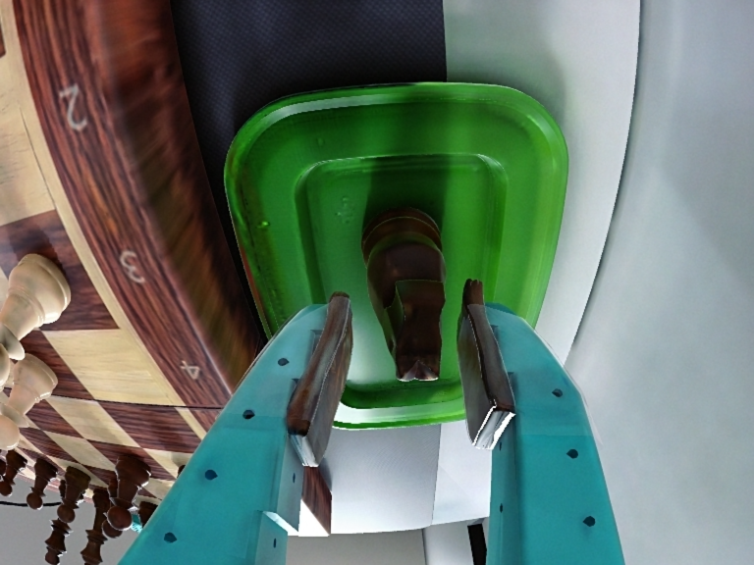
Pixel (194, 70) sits 63 mm from the camera.
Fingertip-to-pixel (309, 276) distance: 31 mm.
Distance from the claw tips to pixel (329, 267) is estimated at 31 mm.
